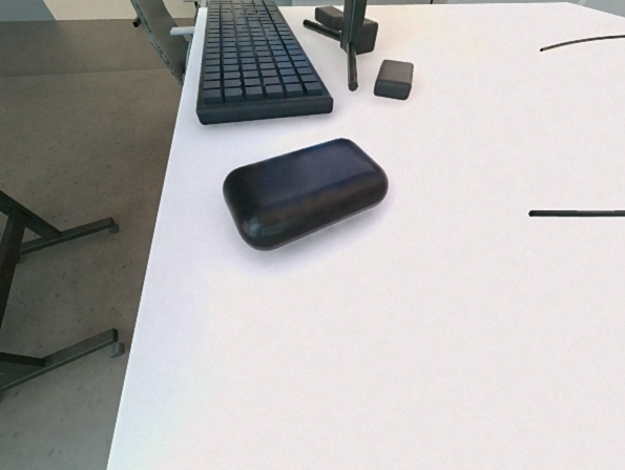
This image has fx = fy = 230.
Prompt: From where this photo was taken, how far away is the keyboard near x=256, y=48? Use a full sentence.
Response: The keyboard near x=256, y=48 appears at a camera distance of 28.0 centimetres.

Prompt: Hey, which is nearer the camera, the point at x=316, y=417 or the black rounded box near x=261, y=198? Use a full sentence.
Response: When the point at x=316, y=417 and the black rounded box near x=261, y=198 are compared by distance to the camera, the closer is the point at x=316, y=417.

Prompt: Need the closer of the point at x=401, y=15 and the point at x=498, y=426 to the camera. Use a full sentence.
Response: Of the point at x=401, y=15 and the point at x=498, y=426, nearest the camera position is the point at x=498, y=426.

Prompt: Depth estimate for the point at x=180, y=328, please. Use a full sentence.
Response: The point at x=180, y=328 is at a depth of 11.4 centimetres.

Prompt: In this picture, how far from the camera is the point at x=392, y=1? Use a full sentence.
Response: The distance from the camera to the point at x=392, y=1 is 93.1 centimetres.

